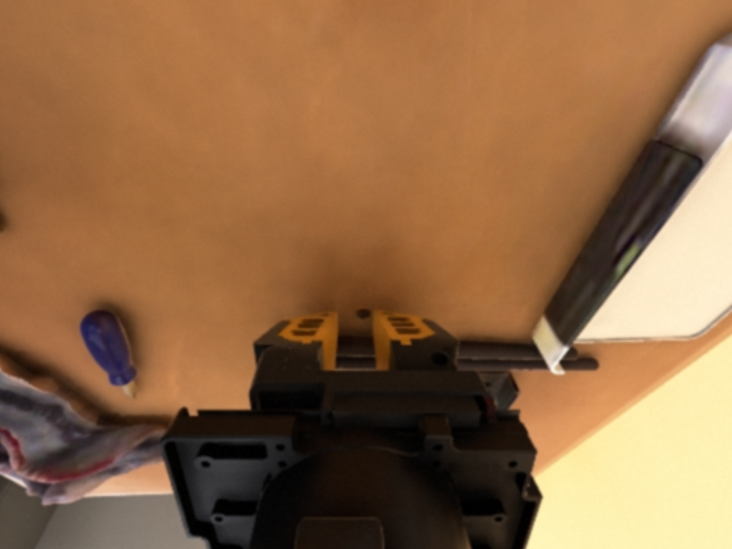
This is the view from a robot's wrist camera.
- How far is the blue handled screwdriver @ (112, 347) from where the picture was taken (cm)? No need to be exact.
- 17 cm
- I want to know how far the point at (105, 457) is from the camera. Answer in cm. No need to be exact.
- 24 cm
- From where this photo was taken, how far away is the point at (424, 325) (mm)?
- 145 mm
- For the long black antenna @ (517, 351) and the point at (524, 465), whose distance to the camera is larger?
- The long black antenna @ (517, 351)
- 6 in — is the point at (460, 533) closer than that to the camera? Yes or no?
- Yes
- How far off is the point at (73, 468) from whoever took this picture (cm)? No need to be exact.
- 23 cm
